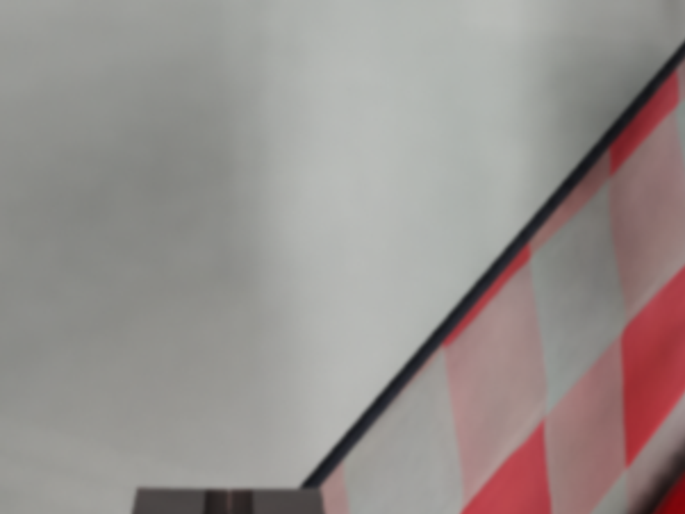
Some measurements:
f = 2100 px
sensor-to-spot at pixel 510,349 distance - 45.7 cm
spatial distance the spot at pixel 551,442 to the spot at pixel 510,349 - 3.9 cm
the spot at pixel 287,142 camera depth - 35.5 cm
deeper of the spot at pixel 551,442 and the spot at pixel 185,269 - the spot at pixel 551,442
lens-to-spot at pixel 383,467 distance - 41.6 cm
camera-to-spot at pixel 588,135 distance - 46.3 cm
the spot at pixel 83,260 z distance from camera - 31.1 cm
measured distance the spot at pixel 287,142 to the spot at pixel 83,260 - 5.7 cm
